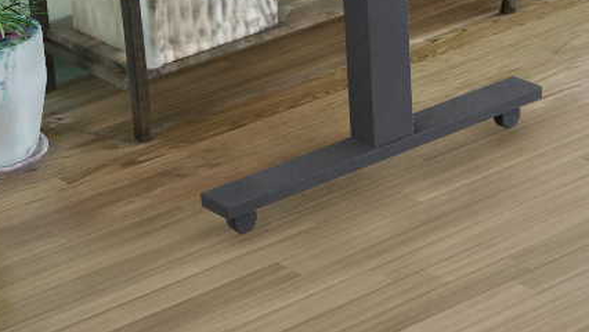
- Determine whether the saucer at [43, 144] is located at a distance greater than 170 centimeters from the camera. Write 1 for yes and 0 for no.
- 1
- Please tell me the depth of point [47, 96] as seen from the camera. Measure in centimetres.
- 355 centimeters.
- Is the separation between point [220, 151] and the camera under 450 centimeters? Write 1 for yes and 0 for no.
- 1
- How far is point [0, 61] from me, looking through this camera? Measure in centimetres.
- 315 centimeters.
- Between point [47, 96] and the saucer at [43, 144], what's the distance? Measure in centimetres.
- 25 centimeters.
